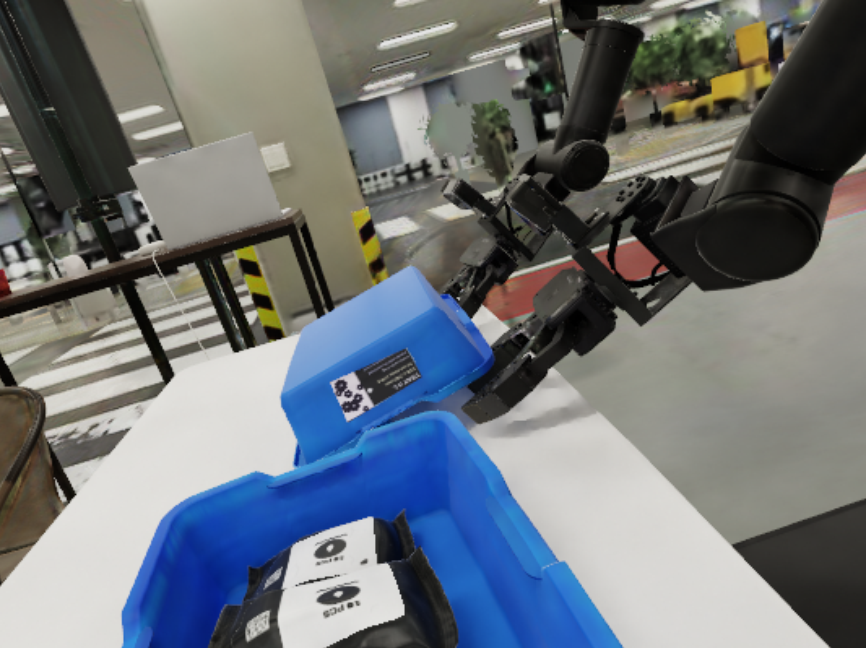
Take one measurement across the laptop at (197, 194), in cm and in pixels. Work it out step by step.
Actual span ≈ 35.0 cm
Edges: (147, 209), (268, 174)
Span in the image = √((268 - 147)² + (209 - 174)²) = 126 px
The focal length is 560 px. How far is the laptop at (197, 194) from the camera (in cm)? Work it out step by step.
Distance from the camera = focal length · actual span / span in the image = 560 · 35.0 / 126 = 155.6 cm
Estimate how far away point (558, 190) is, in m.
0.850
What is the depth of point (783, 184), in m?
0.369
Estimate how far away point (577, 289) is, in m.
0.493
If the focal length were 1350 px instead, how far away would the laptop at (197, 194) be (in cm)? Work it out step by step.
Distance from the camera = focal length · actual span / span in the image = 1350 · 35.0 / 126 = 375.0 cm
